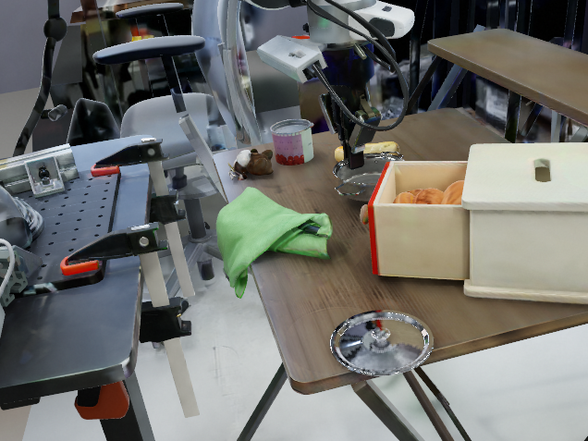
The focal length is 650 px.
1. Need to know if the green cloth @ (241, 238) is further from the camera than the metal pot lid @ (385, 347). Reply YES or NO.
YES
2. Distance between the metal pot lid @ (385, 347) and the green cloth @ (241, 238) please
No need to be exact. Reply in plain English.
That's roughly 28 cm.
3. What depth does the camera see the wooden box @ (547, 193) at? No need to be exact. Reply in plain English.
The depth is 61 cm.
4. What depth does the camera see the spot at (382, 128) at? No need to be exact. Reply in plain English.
It's 71 cm away.
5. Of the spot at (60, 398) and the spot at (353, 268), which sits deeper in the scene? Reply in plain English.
The spot at (60, 398) is further.
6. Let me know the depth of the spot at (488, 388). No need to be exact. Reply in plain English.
It's about 153 cm away.
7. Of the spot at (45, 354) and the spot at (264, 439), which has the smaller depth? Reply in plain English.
Pretty sure it's the spot at (45, 354).
